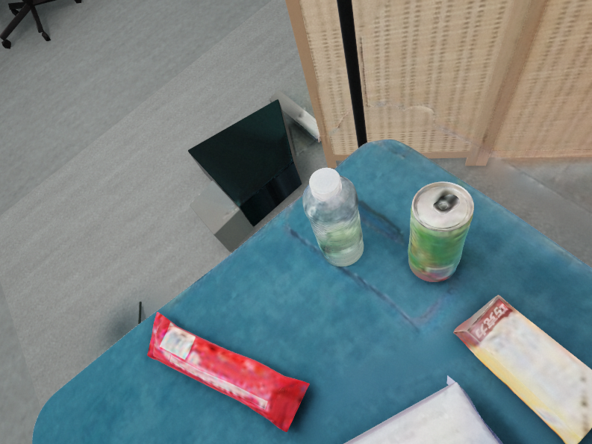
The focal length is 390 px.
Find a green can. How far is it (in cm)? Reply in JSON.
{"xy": [439, 211], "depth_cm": 37.5}
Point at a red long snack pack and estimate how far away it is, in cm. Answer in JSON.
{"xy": [212, 363], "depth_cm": 48.2}
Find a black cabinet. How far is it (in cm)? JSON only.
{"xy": [256, 164], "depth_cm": 143.4}
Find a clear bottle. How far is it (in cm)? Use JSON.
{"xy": [327, 219], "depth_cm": 40.8}
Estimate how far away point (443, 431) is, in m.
0.341
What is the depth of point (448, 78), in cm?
104.4
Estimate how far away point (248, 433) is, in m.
0.480
